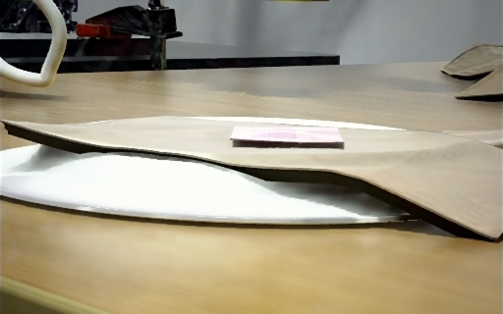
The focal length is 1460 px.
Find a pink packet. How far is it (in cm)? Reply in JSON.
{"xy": [311, 131], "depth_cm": 48.1}
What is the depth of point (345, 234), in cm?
39.3
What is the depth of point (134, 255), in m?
0.356
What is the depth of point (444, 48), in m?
1.332
